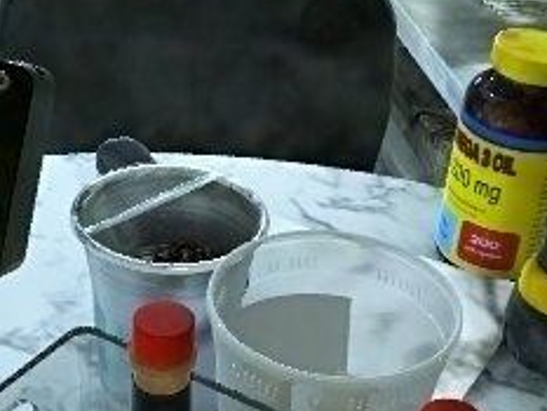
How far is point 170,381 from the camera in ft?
1.390

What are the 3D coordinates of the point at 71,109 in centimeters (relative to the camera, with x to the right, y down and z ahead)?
(-21.6, -10.2, 126.4)

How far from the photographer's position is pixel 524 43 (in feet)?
2.400

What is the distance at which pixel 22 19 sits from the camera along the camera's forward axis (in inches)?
47.51

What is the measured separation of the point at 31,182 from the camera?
0.327 metres

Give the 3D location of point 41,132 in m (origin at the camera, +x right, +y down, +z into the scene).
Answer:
(-0.064, -0.020, 0.326)

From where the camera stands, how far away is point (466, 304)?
0.755m

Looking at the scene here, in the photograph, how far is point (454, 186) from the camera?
770 mm

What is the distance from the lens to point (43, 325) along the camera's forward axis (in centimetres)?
71.0

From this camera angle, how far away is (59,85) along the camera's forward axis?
124.7cm

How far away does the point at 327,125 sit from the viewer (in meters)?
1.288

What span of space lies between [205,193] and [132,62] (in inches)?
23.32

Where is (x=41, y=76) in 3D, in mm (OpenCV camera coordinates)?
(-63, -35, 319)
